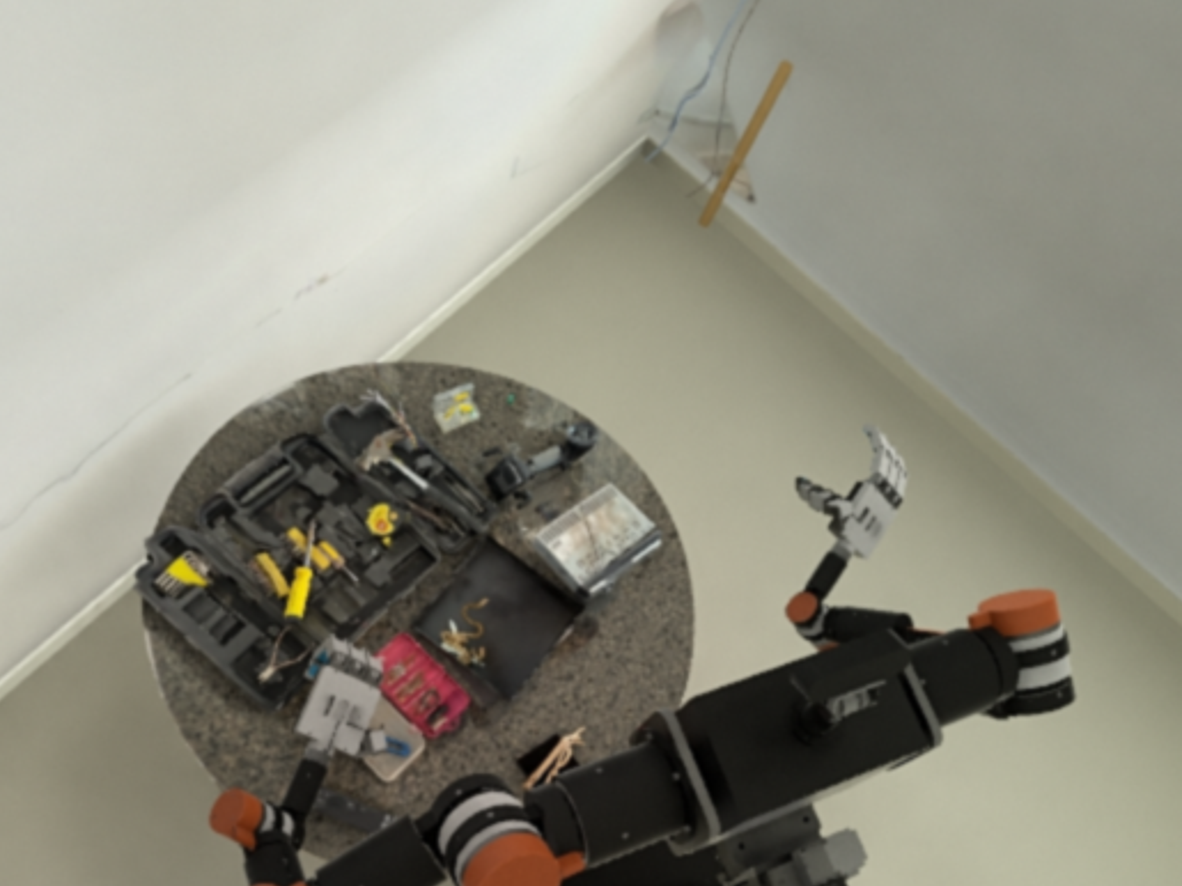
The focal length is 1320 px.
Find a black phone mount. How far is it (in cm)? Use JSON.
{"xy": [577, 439], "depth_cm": 248.2}
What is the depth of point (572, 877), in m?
2.601
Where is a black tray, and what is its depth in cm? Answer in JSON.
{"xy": [510, 591], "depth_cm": 238.4}
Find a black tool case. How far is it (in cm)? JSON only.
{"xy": [210, 611], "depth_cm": 220.8}
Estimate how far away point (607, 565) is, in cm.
239.3
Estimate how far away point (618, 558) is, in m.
2.403
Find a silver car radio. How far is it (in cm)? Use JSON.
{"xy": [570, 552], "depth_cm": 238.9}
